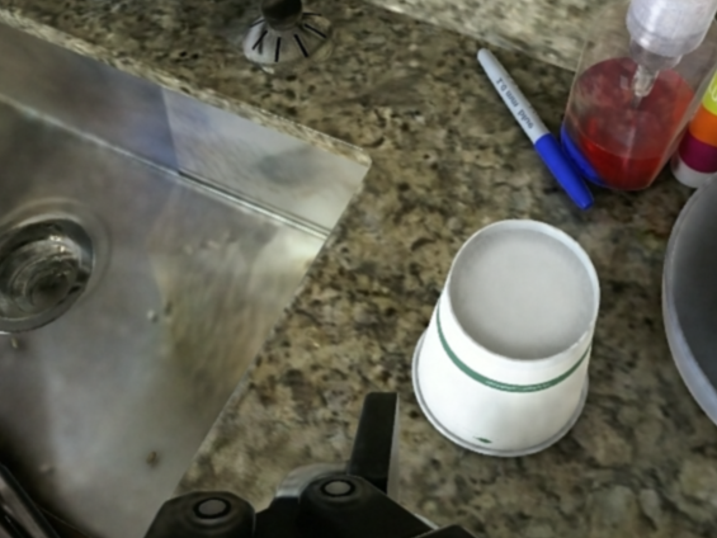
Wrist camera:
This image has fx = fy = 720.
Where along the depth axis is the white cup near (517, 401), counting from the camera?
Answer: About 306 mm from the camera.
In this picture, how far from the camera is the surface at (61, 481)?
Answer: Close to 551 mm.
dist the surface at (321, 298) to the white cup near (517, 401)?
Answer: I'd say 141 mm.
The small striped cone near (302, 28) — depth?
Answer: Maybe 480 mm.
distance the small striped cone near (302, 28) and the small striped cylinder near (692, 161)
Answer: About 261 mm, straight-line.
Checking: how far is the surface at (579, 275) from the surface at (555, 8)?
Answer: ~215 mm
please estimate depth for the small striped cylinder near (692, 161)
Answer: I'd say 401 mm.
